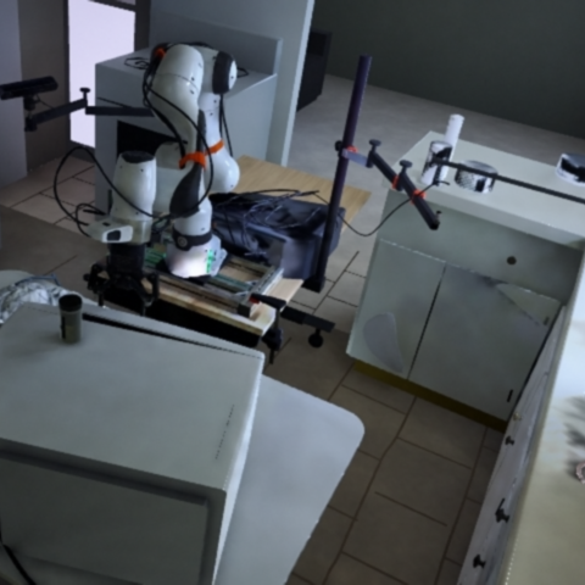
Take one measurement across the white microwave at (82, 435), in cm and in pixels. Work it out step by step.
True span ≈ 49.9 cm
Edge pixels: (51, 561), (114, 309)
Span in the image = √((114 - 51)² + (561 - 309)²) = 260 px
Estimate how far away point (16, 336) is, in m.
1.327
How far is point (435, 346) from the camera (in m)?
2.825
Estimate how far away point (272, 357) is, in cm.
210.0
